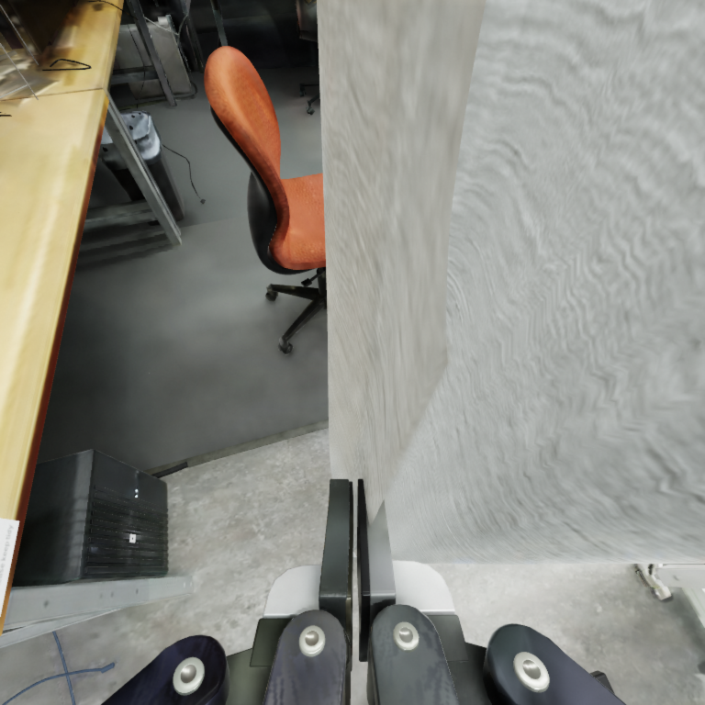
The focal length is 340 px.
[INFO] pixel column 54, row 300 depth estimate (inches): 31.6
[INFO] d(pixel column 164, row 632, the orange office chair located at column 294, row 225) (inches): 55.8
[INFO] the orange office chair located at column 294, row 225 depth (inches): 49.9
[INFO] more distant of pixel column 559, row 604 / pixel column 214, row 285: pixel column 214, row 285
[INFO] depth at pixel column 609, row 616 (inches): 42.6
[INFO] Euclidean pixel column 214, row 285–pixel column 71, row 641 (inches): 58.7
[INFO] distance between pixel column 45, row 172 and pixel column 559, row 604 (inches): 84.9
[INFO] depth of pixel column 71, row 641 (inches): 41.7
